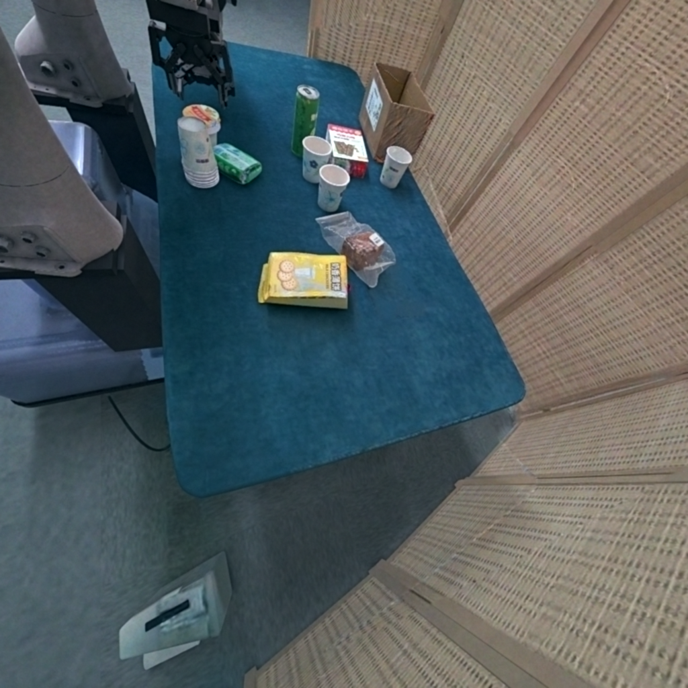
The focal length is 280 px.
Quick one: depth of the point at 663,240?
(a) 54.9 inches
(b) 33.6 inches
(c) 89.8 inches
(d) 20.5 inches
b
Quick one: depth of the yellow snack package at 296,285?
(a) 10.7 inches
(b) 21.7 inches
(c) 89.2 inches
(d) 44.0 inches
b
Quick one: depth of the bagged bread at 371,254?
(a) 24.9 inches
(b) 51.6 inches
a
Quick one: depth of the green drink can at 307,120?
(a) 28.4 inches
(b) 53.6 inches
a
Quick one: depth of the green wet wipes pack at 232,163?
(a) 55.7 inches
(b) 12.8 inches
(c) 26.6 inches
c
